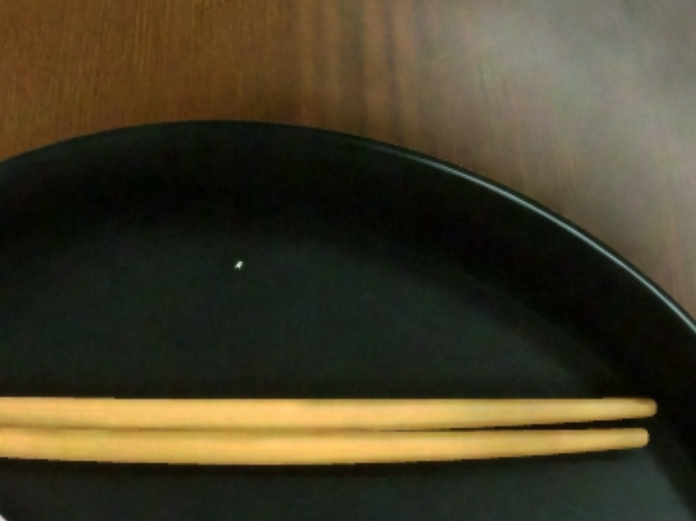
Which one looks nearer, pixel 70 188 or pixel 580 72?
pixel 70 188

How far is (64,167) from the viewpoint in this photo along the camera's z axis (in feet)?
0.498

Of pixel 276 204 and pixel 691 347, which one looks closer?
pixel 691 347

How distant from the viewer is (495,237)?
149 mm

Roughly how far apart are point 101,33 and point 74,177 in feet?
0.203

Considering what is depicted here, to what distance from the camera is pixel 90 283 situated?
0.163 m

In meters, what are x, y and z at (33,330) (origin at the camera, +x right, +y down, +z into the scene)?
(-0.084, 0.017, 0.161)

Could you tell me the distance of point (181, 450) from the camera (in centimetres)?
14.5

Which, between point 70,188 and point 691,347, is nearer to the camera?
point 691,347

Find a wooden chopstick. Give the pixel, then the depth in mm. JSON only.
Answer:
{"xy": [72, 448], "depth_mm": 145}

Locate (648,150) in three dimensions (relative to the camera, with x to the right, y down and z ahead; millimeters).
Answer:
(86, -34, 174)

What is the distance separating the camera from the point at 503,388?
15.4 centimetres

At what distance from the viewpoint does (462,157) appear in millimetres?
174

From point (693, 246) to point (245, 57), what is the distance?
138 mm

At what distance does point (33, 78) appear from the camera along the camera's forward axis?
186mm

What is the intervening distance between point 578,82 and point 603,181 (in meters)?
0.031

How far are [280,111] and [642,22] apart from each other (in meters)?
0.117

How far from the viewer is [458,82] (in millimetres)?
180
